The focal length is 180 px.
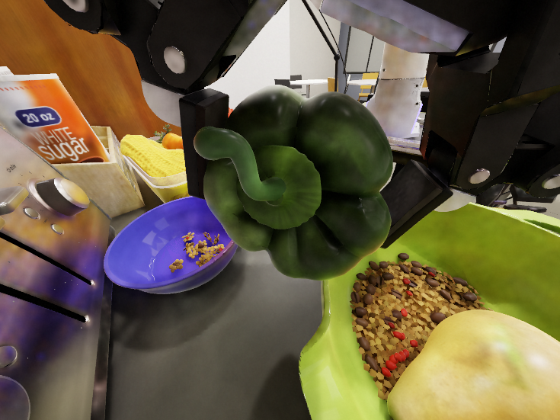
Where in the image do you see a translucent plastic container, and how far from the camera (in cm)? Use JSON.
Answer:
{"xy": [164, 185], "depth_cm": 26.1}

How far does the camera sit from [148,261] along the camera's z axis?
0.744ft

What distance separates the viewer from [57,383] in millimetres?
95

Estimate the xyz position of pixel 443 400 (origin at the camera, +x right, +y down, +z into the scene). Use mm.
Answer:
(85, 98, 89)

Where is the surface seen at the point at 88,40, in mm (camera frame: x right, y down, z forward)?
(-397, -351, 391)

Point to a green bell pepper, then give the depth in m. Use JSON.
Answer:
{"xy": [296, 201], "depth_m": 0.062}

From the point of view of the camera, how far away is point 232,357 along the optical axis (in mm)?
149

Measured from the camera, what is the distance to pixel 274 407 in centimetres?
12.5

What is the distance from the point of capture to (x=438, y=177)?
0.215 feet

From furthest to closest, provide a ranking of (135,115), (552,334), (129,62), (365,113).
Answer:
1. (135,115)
2. (129,62)
3. (552,334)
4. (365,113)

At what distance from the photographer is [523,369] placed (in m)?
0.082

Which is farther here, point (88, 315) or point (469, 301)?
point (469, 301)

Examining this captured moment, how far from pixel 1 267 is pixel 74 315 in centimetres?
5.2

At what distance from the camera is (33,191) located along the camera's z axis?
148mm

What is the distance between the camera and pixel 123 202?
30.3 cm

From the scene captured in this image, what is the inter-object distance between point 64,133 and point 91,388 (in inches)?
11.72

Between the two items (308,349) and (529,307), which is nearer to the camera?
(308,349)

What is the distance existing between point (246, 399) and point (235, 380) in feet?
0.048

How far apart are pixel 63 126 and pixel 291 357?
0.380 meters
